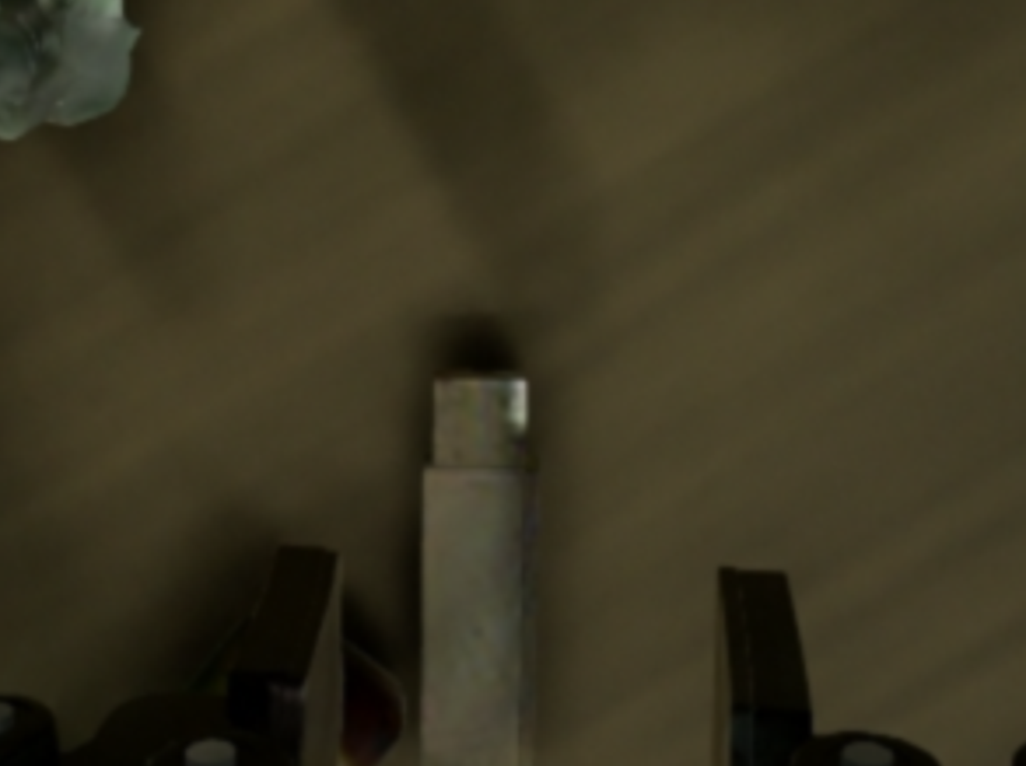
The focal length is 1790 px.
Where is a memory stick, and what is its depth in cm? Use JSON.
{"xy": [470, 662], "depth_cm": 23.0}
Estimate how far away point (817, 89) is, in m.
0.228
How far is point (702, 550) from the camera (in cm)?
23.6
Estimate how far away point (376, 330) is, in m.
0.231
